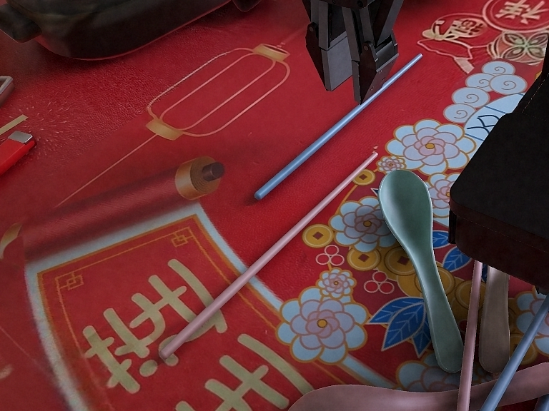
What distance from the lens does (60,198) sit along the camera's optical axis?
50.2 centimetres

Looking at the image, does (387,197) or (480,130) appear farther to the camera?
(480,130)

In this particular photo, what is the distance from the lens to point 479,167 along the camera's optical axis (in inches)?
7.94

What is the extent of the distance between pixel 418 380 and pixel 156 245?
208mm

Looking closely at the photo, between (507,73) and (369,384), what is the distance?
325mm

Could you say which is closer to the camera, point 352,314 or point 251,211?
point 352,314

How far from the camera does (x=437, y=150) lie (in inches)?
19.02

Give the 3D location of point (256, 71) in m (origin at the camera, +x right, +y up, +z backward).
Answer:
(-0.017, 0.130, -0.596)

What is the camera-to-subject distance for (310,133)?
0.519 metres

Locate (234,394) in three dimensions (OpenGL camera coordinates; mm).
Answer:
(-23, -110, -358)

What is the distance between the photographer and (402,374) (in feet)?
1.159

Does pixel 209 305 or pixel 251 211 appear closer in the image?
pixel 209 305

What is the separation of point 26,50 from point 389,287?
509 millimetres

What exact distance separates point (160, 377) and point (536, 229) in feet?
0.850

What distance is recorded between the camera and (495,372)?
1.127 ft

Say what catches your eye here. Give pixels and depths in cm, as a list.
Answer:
- blue chopstick (517, 359): 33.1 cm
- pink chopstick (224, 295): 40.2 cm
- green spoon (413, 204): 43.5 cm
- beige spoon (497, 316): 35.5 cm
- red lighter (17, 151): 54.0 cm

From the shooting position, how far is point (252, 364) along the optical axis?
37.0 cm

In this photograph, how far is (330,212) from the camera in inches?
17.74
